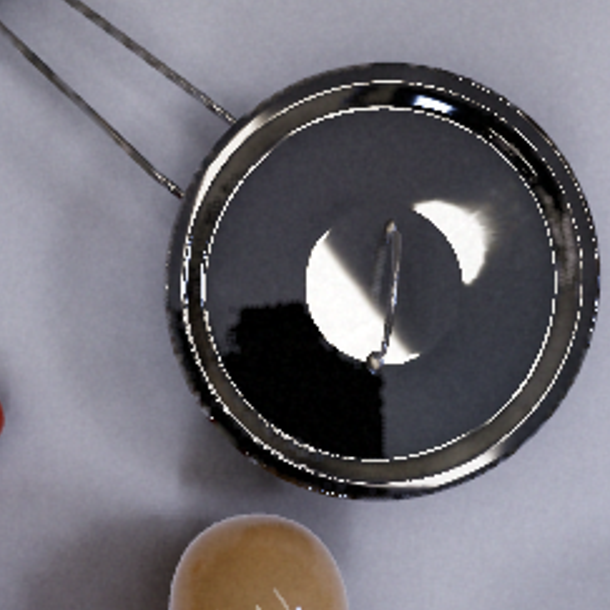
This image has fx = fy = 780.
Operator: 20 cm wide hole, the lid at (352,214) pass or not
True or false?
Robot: True.
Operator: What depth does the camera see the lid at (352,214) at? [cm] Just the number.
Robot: 17.7
